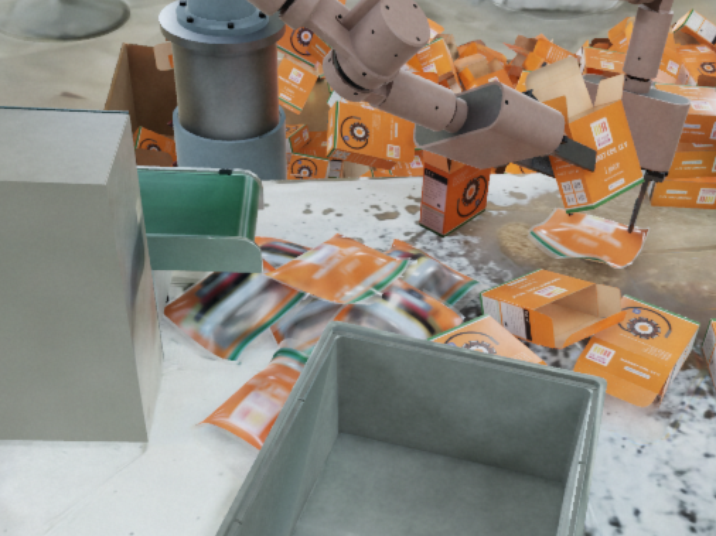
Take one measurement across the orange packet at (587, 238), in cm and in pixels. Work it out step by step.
True span ≈ 16.3 cm
Opposite edges: (532, 227), (640, 250)
Span in the image = √((640 − 532)² + (250 − 227)²) = 110 px
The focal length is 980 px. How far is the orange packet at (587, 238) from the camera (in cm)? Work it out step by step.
Depth = focal length × true span / span in the image = 980 × 16.3 / 110 = 145.2 cm
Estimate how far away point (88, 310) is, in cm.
94.7
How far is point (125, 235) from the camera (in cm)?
93.8
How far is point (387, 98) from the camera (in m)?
0.996
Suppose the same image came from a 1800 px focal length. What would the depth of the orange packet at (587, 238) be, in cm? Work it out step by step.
Depth = focal length × true span / span in the image = 1800 × 16.3 / 110 = 266.7 cm
